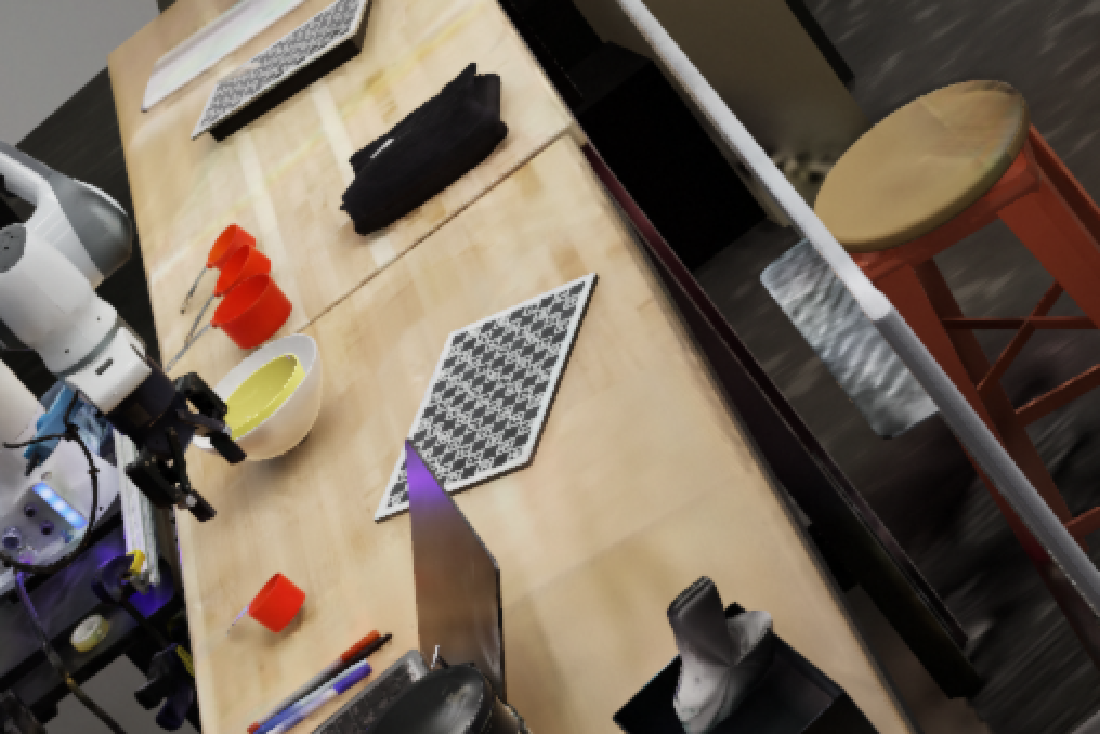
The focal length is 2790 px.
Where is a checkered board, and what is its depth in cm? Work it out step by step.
Position in the image: (286, 68)
Opposite edges: (192, 130), (369, 12)
Size in the image = sqrt((369 - 192)**2 + (130 - 12)**2) = 213 px
Physical size ~ 30.6 cm
Distance = focal length * physical size / size in the image = 2790 * 30.6 / 213 = 400.8 cm
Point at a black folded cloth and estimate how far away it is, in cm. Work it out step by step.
Position in the image: (382, 176)
Opposite edges: (346, 212), (499, 94)
Size in the image = sqrt((499 - 346)**2 + (212 - 94)**2) = 193 px
Physical size ~ 24.0 cm
Distance = focal length * physical size / size in the image = 2790 * 24.0 / 193 = 346.9 cm
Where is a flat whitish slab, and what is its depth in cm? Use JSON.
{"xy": [252, 16], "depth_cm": 433.8}
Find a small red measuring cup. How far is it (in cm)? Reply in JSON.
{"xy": [276, 615], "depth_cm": 275.0}
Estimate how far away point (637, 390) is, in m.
2.686
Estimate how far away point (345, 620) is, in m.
2.711
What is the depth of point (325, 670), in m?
2.642
